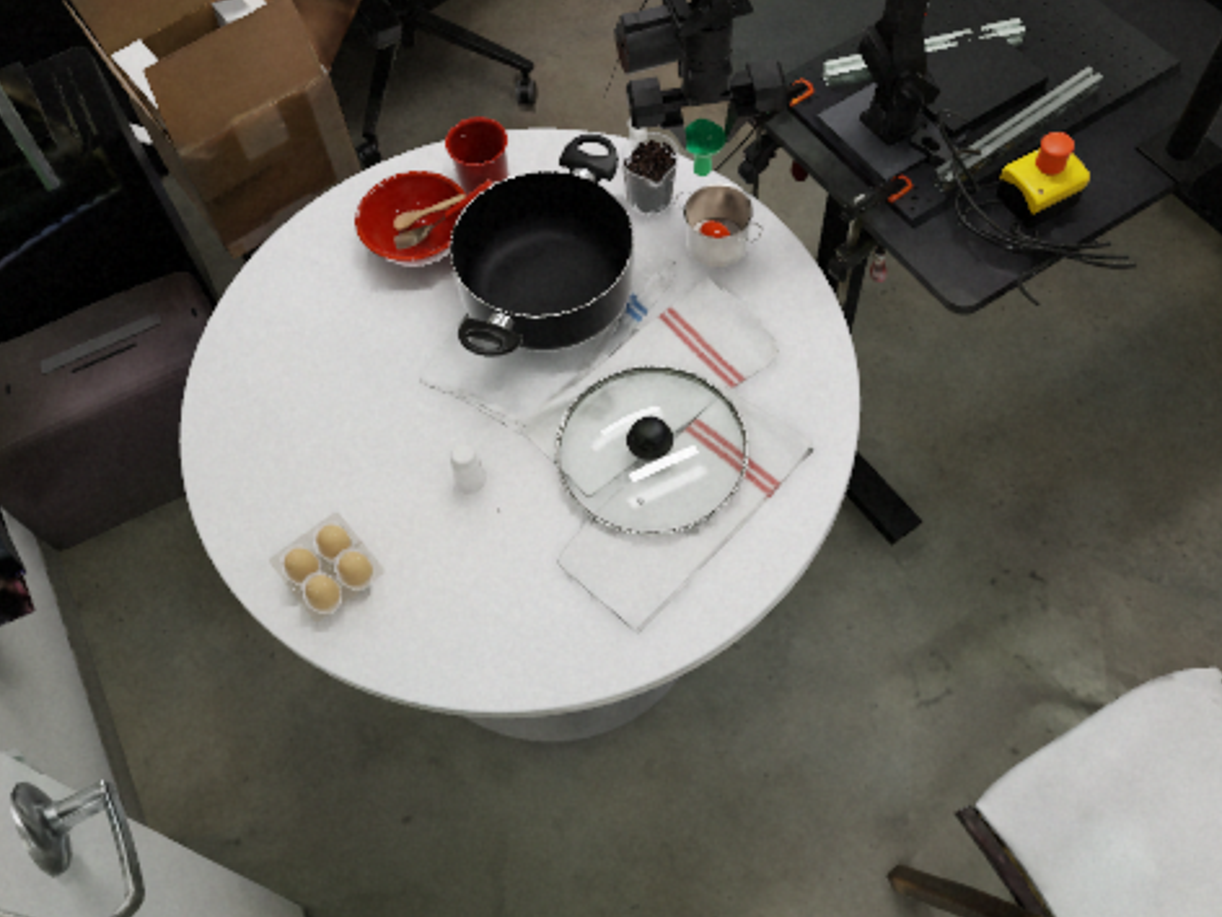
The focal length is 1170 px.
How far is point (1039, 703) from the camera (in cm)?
201.2
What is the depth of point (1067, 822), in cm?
155.0
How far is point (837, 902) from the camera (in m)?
1.895
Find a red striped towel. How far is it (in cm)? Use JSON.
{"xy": [702, 319], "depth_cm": 157.7}
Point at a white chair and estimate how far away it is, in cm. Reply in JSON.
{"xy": [1194, 806], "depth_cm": 156.6}
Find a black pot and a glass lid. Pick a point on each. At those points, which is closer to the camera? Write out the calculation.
Black pot: pixel (570, 252), depth: about 164.8 cm
Glass lid: pixel (664, 433), depth: about 143.7 cm
Compare the depths: 143.7 < 164.8
Closer to the camera: glass lid
